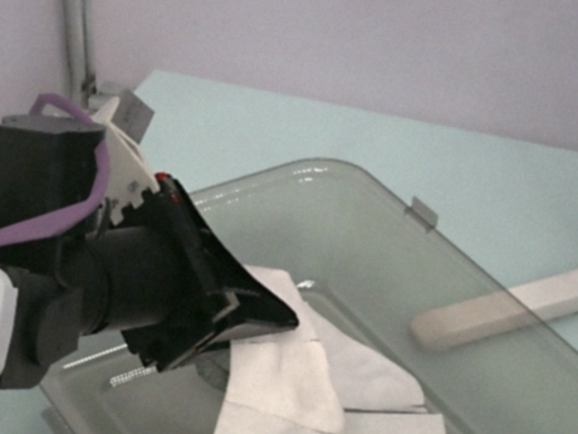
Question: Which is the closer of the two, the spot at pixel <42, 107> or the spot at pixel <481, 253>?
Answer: The spot at pixel <42, 107> is closest.

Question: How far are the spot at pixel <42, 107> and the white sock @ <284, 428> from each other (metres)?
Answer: 0.24 m or so.

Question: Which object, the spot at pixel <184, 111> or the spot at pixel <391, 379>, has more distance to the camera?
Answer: The farther one is the spot at pixel <184, 111>.

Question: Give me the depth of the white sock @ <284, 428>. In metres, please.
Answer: About 1.00 m.

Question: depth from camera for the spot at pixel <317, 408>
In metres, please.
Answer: Looks like 1.02 m.

